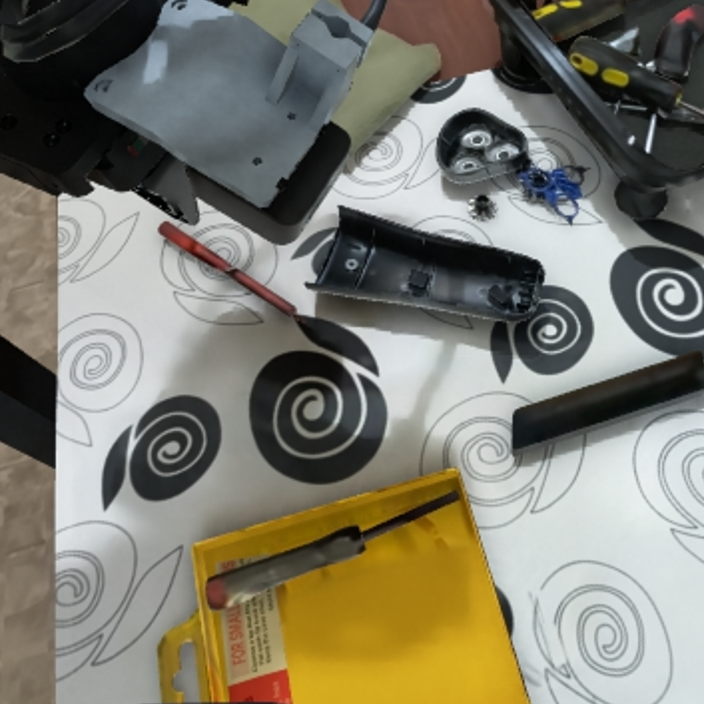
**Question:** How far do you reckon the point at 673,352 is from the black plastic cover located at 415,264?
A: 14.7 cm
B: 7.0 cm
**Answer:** A

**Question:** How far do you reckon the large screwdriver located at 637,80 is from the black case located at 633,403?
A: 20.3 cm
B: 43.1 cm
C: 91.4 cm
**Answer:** A

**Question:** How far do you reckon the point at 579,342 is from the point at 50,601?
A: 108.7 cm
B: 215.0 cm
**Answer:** A

